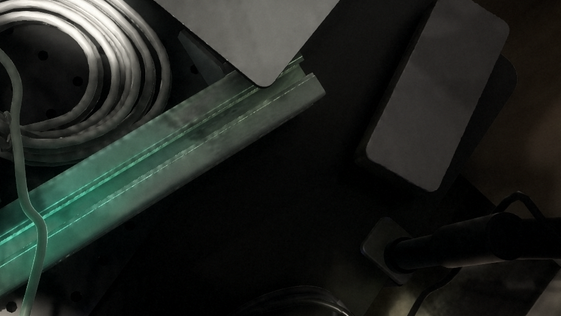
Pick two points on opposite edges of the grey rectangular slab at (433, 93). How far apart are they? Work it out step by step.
Physical span ~ 13.3 cm
Opposite edges: (389, 183), (478, 4)
Span in the image = sqrt((478 - 389)**2 + (183 - 4)**2) = 200 px
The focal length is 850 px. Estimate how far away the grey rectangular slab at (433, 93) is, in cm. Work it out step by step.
Distance = focal length * physical span / span in the image = 850 * 13.3 / 200 = 56.5 cm
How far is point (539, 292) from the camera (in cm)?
136.3
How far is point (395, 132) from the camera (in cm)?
52.3
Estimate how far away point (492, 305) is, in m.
1.343
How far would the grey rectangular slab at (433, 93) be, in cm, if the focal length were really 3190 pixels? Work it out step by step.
Distance = focal length * physical span / span in the image = 3190 * 13.3 / 200 = 212.1 cm
